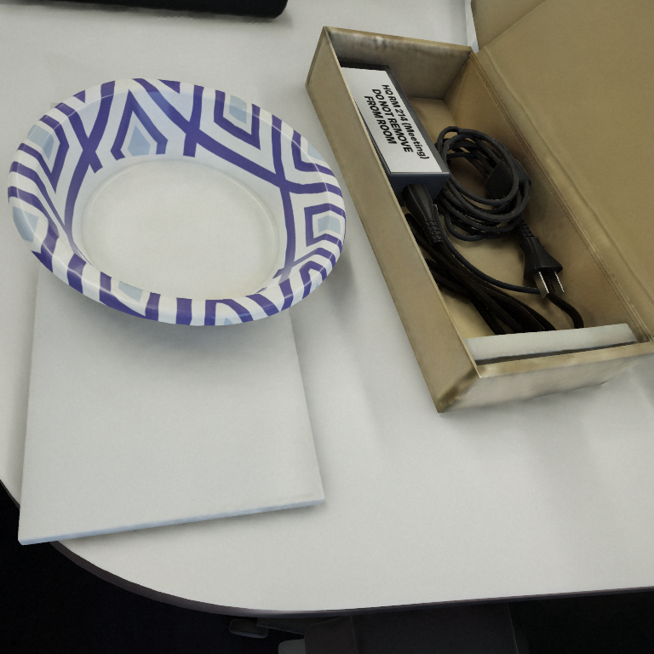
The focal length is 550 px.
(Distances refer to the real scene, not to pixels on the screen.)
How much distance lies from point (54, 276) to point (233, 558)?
0.146 m

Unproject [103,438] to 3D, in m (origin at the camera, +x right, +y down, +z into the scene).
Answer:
(-0.088, 0.044, 0.216)

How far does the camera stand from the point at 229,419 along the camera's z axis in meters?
0.236

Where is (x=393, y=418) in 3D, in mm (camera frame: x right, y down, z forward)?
(33, 46, 271)

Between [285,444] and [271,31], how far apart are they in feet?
1.099

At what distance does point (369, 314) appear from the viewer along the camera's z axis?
302mm

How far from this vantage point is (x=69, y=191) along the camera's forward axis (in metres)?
0.254

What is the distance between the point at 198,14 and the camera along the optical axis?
40.4 centimetres

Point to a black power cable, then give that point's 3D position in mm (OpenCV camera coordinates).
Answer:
[516, 310], at (109, -10, 314)

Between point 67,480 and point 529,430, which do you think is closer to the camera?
point 67,480

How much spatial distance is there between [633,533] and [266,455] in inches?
7.69

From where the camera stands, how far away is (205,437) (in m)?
0.229

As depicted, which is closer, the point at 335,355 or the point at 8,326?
the point at 8,326

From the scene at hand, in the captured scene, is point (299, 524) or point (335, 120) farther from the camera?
point (335, 120)

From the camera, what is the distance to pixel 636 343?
30.4 centimetres

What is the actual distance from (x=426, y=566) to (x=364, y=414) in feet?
0.239

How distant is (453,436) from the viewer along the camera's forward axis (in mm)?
277

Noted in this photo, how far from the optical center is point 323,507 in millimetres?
237
